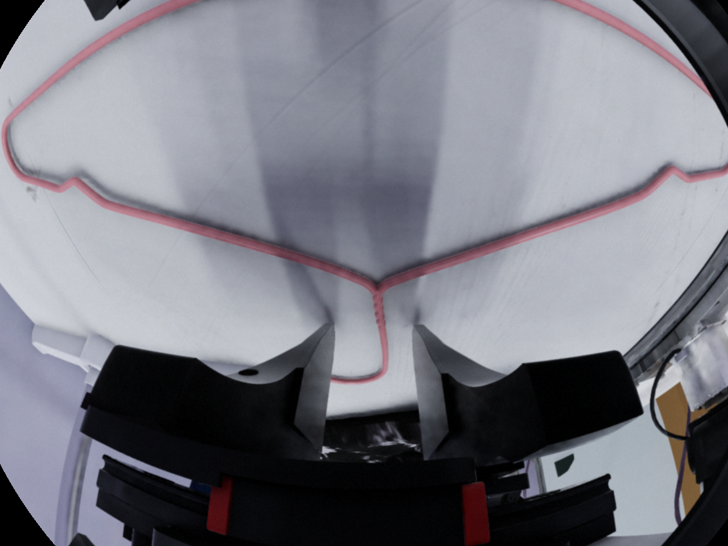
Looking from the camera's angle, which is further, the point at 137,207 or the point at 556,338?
the point at 556,338

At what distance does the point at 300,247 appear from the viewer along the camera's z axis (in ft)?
0.387

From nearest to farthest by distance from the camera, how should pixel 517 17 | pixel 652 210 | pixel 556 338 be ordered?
pixel 517 17
pixel 652 210
pixel 556 338

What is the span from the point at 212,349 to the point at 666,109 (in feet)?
0.941

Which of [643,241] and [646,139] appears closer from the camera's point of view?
[646,139]

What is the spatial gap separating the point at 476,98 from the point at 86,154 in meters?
0.154

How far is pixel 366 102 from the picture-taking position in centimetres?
7.6

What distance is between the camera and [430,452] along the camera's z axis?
0.095m

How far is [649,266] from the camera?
0.120 metres

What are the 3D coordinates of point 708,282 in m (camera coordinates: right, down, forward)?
(0.303, 0.011, 0.130)

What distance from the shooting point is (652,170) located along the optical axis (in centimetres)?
7.8

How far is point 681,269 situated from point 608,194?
5.02 inches

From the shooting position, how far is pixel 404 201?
10.1 cm

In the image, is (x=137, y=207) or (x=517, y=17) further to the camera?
(x=137, y=207)

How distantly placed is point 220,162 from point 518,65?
0.101 metres

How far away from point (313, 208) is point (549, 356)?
8.05 inches

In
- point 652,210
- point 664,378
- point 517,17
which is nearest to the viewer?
point 517,17

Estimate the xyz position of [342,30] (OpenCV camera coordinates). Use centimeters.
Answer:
(-0.7, -6.5, 6.1)

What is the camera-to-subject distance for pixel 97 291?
148 millimetres

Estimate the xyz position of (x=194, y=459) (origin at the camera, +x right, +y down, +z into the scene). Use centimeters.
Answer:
(-2.1, 2.2, 2.7)

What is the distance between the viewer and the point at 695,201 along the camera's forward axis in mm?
83

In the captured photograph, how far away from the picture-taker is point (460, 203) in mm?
101

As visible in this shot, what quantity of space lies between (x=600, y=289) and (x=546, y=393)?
153 millimetres
